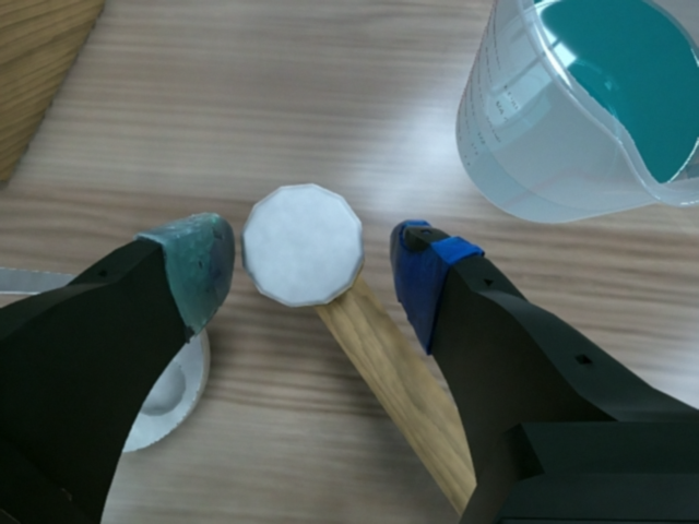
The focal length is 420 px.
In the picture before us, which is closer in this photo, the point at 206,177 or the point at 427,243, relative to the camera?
the point at 427,243

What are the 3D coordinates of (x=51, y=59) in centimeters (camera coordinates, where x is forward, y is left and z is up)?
(16.7, 11.9, 8.1)

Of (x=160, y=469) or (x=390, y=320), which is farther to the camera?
(x=160, y=469)

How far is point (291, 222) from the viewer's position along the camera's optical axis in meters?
0.108

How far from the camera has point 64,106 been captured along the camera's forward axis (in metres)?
0.176

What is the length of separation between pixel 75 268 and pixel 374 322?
0.126 metres

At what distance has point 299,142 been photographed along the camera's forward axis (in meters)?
0.173

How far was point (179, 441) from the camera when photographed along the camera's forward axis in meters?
0.162

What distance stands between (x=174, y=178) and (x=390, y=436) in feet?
0.442

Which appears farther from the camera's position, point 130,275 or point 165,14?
point 165,14

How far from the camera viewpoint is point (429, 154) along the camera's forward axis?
0.172m

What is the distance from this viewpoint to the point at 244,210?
0.171m

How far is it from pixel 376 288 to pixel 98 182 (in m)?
0.122

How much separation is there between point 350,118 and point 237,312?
92mm

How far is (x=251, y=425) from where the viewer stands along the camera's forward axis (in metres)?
0.163

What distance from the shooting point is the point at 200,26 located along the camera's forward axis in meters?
0.179

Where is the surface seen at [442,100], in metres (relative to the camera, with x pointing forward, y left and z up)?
(0.174, -0.039, 0.067)
